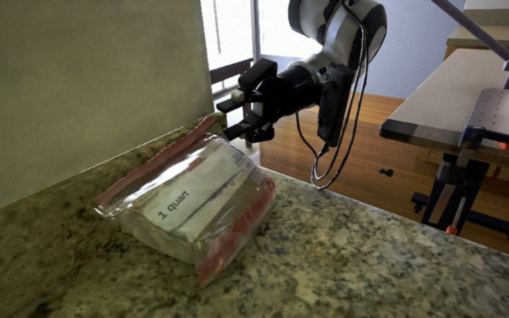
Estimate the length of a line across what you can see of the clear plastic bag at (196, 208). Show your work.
Physical span ≈ 17.1 cm
Endpoints: (147, 245), (258, 163)
Span in the image = √((258 - 147)² + (245 - 163)²) = 138 px
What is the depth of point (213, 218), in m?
0.296
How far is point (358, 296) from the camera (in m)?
0.275
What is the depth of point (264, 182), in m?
0.372
